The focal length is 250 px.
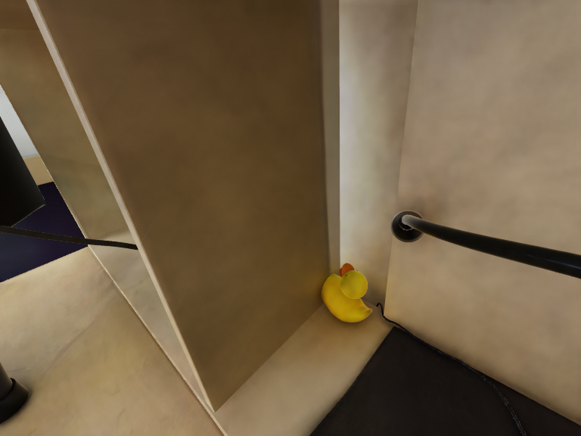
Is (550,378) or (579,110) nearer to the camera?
(579,110)

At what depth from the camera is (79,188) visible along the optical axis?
2.044 feet

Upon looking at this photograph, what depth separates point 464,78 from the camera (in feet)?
0.658

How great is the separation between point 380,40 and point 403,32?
2.4 cm

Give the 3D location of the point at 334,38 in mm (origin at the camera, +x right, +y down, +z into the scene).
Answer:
(47, -188, 267)

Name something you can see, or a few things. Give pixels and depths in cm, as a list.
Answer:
- black cable [43,235]: 25.1 cm
- small yellow duck [350,306]: 36.1 cm
- black gooseneck microphone [569,263]: 7.8 cm

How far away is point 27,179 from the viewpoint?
1.808ft

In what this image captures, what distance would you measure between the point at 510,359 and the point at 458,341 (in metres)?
0.046

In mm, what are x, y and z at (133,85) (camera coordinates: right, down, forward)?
(-94, -79, 152)

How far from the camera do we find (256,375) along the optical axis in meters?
0.315

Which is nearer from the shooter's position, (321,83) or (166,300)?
(166,300)

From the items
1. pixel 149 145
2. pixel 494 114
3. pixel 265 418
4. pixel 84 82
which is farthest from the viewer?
pixel 265 418

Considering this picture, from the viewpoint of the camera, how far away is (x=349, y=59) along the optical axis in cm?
30.3

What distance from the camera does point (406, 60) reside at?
26.5 centimetres

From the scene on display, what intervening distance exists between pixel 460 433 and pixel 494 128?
280mm

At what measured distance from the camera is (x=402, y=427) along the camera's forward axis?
25.1 centimetres

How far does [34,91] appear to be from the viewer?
52.8 cm

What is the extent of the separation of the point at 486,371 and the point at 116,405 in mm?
444
